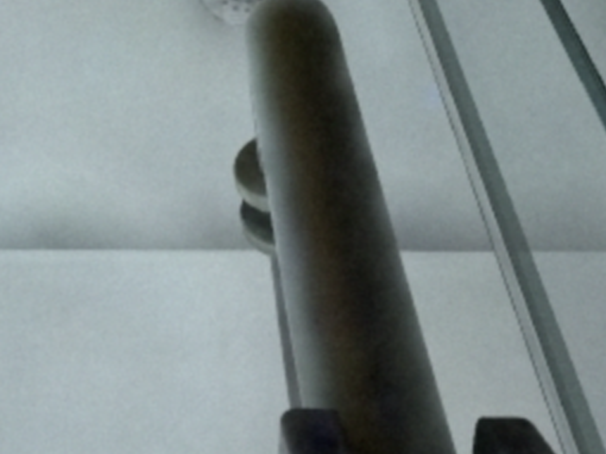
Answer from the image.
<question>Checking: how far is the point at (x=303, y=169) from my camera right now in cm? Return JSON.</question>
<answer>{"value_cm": 21.6}</answer>
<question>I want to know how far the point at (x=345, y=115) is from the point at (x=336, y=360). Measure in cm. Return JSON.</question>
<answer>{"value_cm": 6.0}</answer>
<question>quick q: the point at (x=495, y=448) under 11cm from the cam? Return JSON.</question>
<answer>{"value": false}</answer>
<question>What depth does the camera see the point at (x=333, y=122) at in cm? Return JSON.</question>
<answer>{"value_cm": 22.6}</answer>
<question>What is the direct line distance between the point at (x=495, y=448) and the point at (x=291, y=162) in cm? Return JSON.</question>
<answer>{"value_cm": 7.2}</answer>
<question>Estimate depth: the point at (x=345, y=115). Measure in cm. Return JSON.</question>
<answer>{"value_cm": 22.9}</answer>
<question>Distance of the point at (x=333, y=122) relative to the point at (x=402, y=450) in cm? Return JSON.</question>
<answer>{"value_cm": 7.4}</answer>
